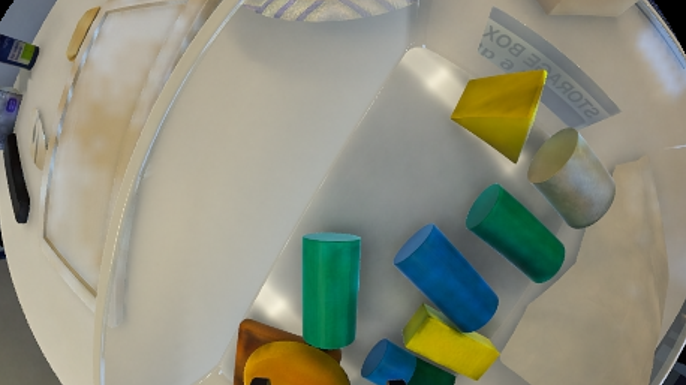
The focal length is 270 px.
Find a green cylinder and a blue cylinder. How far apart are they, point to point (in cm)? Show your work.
Green cylinder: at (327, 303), depth ~ 13.0 cm
Blue cylinder: at (421, 261), depth ~ 12.3 cm
Difference across the image ~ 5.0 cm
Depth difference = 13.0 - 12.3 = 0.7 cm
Straight-line distance = sqrt(difference across the image**2 + depth difference**2) = sqrt(5.0**2 + 0.7**2) = 5.0 cm
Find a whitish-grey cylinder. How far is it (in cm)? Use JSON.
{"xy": [575, 173], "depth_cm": 9.6}
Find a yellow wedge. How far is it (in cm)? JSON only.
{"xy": [484, 99], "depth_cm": 11.8}
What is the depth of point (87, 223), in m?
0.19
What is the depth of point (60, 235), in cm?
19.7
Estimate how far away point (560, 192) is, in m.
0.11
